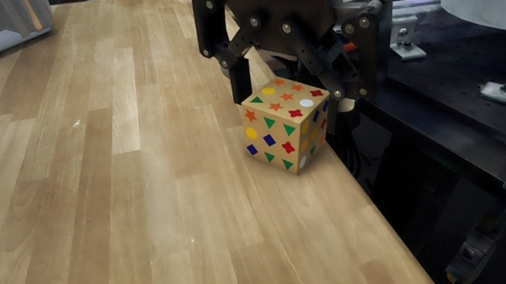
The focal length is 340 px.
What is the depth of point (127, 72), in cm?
45.4
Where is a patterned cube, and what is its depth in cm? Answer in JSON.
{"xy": [275, 119], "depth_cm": 27.2}
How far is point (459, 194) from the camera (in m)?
1.258
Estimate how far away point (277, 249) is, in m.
0.241
